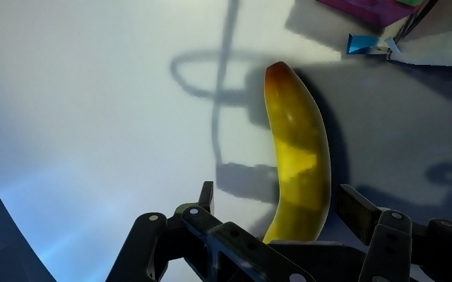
The left-right offset of the spot at pixel column 199, row 117 with respect to the end effector is 6 centimeters left.
Measured sideways from the fingers, the position of the spot at pixel column 138, row 195 is 15 centimeters left.
Your fingertips get to the spot at pixel column 282, row 5 if you move the hand 0 centimeters right, 13 centimeters up and 1 centimeter forward.
Aiming the end effector at the spot at pixel column 138, row 195 requires, in the camera image, a move down.
The approach-axis offset between the TCP and the spot at pixel column 138, row 195 is 10 centimeters.
In the wrist camera image, the vertical offset of the spot at pixel column 199, row 117 from the gripper's pointing line is 5 centimeters up.
Seen from the camera, the spot at pixel column 199, row 117 lies at a depth of 20 centimeters.
